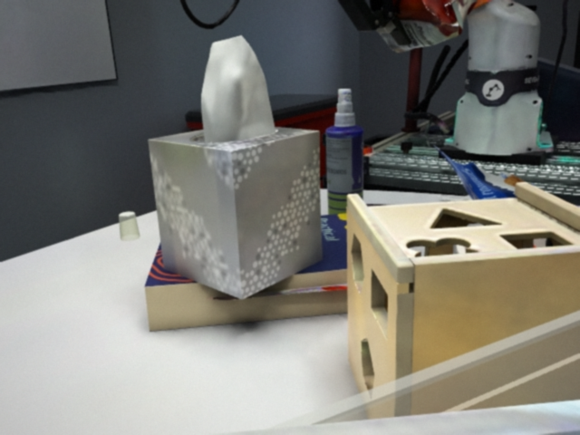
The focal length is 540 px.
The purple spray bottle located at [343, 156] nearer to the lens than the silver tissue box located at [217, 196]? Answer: No.
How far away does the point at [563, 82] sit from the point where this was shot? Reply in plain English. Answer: Close to 1.062 m.
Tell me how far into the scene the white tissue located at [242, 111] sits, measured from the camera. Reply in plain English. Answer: Looks like 0.466 m.
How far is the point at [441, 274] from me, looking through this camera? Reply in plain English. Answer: The camera is 0.276 m from the point at [441, 274].
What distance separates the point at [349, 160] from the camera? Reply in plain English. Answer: The depth is 0.727 m.
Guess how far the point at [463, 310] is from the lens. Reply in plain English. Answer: It's roughly 0.284 m from the lens.
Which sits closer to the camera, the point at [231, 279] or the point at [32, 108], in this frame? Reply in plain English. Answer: The point at [231, 279] is closer to the camera.
